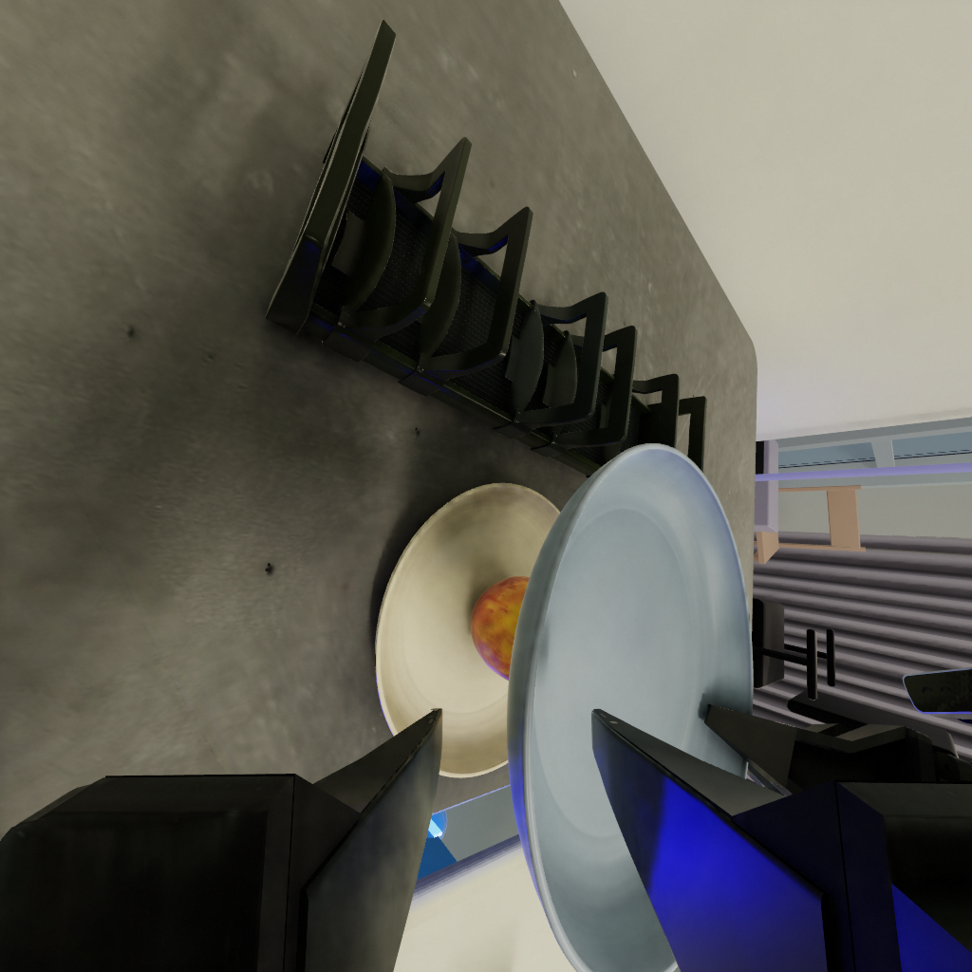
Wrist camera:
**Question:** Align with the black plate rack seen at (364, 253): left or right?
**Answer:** left

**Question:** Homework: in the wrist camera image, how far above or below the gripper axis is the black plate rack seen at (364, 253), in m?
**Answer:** up by 0.218 m

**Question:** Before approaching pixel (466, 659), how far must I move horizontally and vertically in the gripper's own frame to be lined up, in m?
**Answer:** left by 0.023 m, down by 0.035 m

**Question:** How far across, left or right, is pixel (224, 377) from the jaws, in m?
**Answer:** left by 0.140 m

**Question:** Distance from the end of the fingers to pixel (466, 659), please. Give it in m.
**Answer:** around 0.163 m

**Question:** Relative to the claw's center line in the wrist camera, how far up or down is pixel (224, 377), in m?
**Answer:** up by 0.136 m

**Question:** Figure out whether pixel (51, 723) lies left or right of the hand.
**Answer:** left

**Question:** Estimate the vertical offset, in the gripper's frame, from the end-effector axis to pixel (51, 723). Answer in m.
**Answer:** down by 0.015 m

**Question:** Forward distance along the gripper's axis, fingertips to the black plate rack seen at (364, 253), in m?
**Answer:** around 0.072 m

